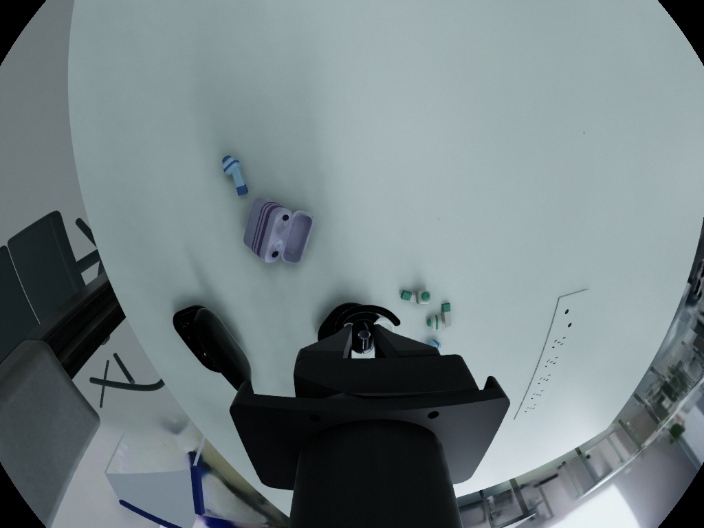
- At what distance from the camera does the lavender earbud case at pixel (291, 236) appear?
(A) 239 millimetres
(B) 486 millimetres
- (A)
- Please determine whether point (275, 465) is closer to the camera than the light blue earbud at pixel (232, 163).
(A) No
(B) Yes
- (B)
- distance from camera to point (299, 359)?
(A) 53 millimetres
(B) 107 millimetres
- (B)
- So how far away from us is the black earbud case at pixel (213, 335) in this picture?
(A) 429 millimetres
(B) 602 millimetres
(C) 306 millimetres
(D) 219 millimetres
- (D)
- How far does the small white earbud at pixel (446, 321) lie from the point of view of this shot?
(A) 283 millimetres
(B) 712 millimetres
(C) 448 millimetres
- (A)
- In terms of distance to the camera, which is greater: point (249, 237) or point (318, 458)?
(A) point (318, 458)
(B) point (249, 237)
- (B)
- Camera-to-point (425, 468) range?
(A) 65 millimetres
(B) 127 millimetres
- (A)
- What's the distance to point (346, 339) from the camera position?
(A) 206 millimetres
(B) 133 millimetres
- (B)
